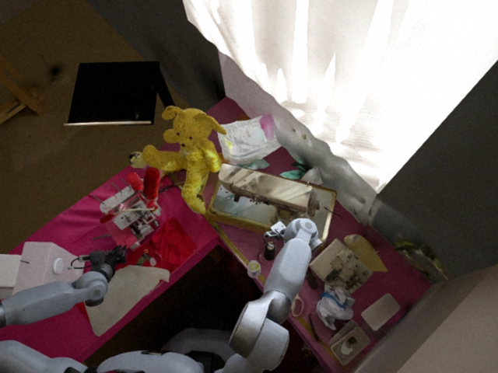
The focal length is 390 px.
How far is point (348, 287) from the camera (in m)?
1.403
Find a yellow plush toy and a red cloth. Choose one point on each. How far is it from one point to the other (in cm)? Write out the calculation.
Yellow plush toy: at (189, 136), depth ≈ 149.1 cm
Red cloth: at (163, 255), depth ≈ 163.0 cm
Offset across the image ≈ 49.6 cm
Depth offset = 163.0 - 149.1 = 13.9 cm
Distance = √(offset across the image² + depth offset²) = √(49.6² + 13.9²) = 51.5 cm
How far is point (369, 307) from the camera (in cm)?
150.1
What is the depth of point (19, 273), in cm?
136.0
